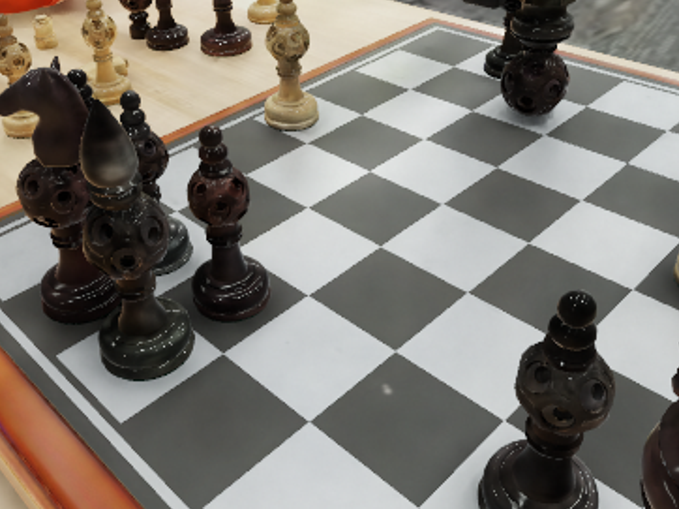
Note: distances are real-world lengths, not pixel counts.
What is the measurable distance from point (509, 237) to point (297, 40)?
0.443 feet

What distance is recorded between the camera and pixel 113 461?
0.21m

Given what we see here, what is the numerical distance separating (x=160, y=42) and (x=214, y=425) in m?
0.35

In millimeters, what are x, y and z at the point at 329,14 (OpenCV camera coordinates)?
(-8, -184, 558)

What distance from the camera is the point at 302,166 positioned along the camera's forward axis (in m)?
0.34

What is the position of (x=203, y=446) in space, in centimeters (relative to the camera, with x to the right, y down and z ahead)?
(-3.9, 5.4, 21.5)

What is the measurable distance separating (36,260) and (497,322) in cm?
17.4

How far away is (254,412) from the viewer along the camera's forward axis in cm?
22.5

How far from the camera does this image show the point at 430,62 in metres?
0.43

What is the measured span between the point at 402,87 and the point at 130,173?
0.770 ft

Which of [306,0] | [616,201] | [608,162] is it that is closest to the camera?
[616,201]

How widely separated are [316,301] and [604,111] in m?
0.20

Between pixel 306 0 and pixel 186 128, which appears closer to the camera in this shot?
pixel 186 128

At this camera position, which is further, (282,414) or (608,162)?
(608,162)

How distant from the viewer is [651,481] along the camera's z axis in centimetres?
10.6

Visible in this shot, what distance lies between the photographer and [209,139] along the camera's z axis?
22.3 cm

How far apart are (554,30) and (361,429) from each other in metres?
0.21

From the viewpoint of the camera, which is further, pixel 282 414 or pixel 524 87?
pixel 524 87

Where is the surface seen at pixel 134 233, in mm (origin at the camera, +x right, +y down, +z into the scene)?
(-58, -6, 204)

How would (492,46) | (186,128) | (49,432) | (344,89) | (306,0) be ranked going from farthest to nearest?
1. (306,0)
2. (492,46)
3. (344,89)
4. (186,128)
5. (49,432)

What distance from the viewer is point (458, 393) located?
0.23 m

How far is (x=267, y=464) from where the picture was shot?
21.0 cm

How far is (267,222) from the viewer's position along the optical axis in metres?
0.30
